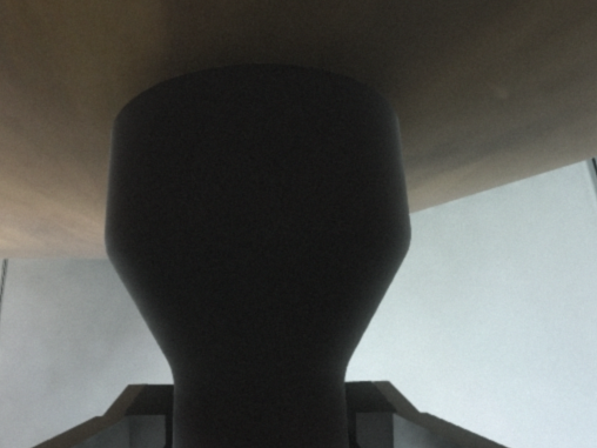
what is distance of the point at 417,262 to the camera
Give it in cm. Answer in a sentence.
Measured from the camera, the point at 417,262 is 30.2 cm away.
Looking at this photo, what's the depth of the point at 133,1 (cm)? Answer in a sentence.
The point at 133,1 appears at a camera distance of 5.0 cm.
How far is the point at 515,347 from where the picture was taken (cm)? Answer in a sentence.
The z-distance from the camera to the point at 515,347 is 24.1 cm.
